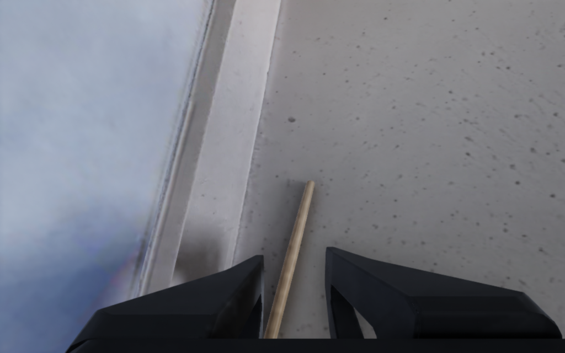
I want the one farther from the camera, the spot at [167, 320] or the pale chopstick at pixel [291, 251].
the pale chopstick at pixel [291, 251]
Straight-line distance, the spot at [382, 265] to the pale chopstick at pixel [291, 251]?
7.2 cm
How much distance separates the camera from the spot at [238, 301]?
7.4 cm
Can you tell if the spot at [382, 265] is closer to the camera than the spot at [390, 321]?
no
